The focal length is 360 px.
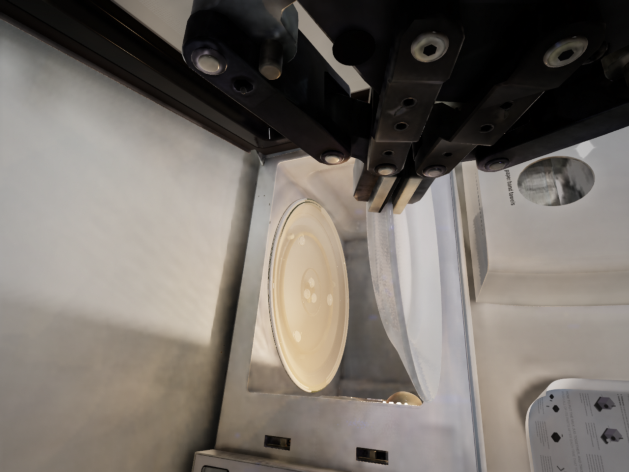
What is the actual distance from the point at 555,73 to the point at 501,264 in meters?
0.45

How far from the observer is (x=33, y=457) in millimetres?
228

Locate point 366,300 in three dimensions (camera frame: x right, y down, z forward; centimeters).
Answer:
(9.2, 11.4, 64.1)

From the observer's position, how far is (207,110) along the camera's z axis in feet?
1.18

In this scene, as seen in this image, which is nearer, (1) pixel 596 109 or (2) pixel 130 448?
(1) pixel 596 109

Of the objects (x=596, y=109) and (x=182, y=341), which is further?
(x=182, y=341)

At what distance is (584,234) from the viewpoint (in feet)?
1.43

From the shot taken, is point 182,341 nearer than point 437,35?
No

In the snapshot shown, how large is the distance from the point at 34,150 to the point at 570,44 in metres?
0.30

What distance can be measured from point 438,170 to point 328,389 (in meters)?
0.51

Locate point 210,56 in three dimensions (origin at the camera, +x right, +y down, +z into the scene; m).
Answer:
(-0.022, -0.038, 0.077)

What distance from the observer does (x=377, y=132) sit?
9.4cm

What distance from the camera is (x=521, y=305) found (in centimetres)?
54.5

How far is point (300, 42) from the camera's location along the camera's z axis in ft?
0.33

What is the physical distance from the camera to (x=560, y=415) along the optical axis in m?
0.48

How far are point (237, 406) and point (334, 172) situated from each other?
31.9 cm

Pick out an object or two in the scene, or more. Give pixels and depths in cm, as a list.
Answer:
- microwave turntable (300, 263): 49.6 cm
- plate (414, 233): 29.8 cm

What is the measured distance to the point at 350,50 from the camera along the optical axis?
0.253 feet
